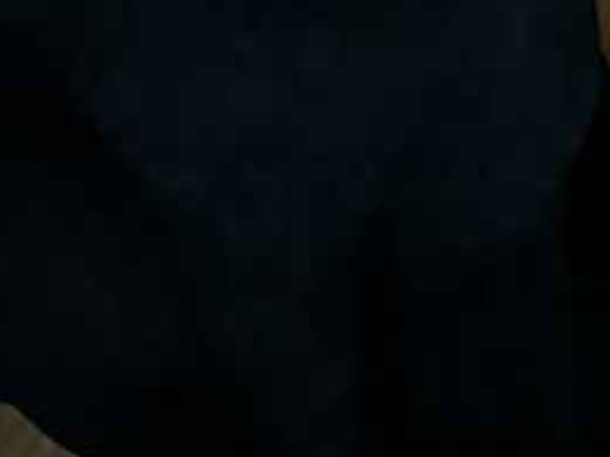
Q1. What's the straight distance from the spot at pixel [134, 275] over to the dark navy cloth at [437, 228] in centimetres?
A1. Somewhere around 4.7 centimeters.

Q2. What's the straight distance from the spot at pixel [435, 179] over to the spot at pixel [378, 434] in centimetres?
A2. Somewhere around 4.7 centimeters.

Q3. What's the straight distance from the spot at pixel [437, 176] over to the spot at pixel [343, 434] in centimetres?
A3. Somewhere around 4.8 centimeters.

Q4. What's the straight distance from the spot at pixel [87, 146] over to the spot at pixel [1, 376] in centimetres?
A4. Somewhere around 3.9 centimeters.

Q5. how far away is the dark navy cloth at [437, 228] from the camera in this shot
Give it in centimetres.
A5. 9.1 centimeters from the camera.

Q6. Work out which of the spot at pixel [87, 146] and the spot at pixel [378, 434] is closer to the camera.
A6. The spot at pixel [87, 146], by the look of it.

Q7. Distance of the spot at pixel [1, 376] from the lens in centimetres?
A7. Close to 8.9 centimeters.

